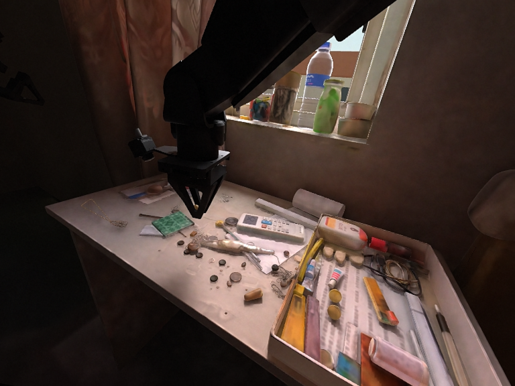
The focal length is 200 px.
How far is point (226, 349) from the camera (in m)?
0.83
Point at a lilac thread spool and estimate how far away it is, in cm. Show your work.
Position in the image: (409, 363)
Edge pixels: (392, 373), (406, 351)
Apparent size = √((406 - 392)² + (373 - 351)²) = 26 px
Real size ≈ 2.7 cm
Depth = focal length × real size / apparent size = 200 × 2.7 / 26 = 20.8 cm
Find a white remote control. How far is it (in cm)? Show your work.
Position in the image: (257, 228)
Edge pixels: (238, 221), (304, 234)
Apparent size = √((304 - 238)² + (234 - 221)²) = 67 px
Real size ≈ 14.6 cm
Depth = focal length × real size / apparent size = 200 × 14.6 / 67 = 43.6 cm
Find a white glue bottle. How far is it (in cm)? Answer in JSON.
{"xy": [342, 237], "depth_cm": 39.2}
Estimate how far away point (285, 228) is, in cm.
42.8
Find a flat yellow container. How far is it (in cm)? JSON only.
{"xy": [292, 331], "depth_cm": 23.3}
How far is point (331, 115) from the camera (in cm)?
50.6
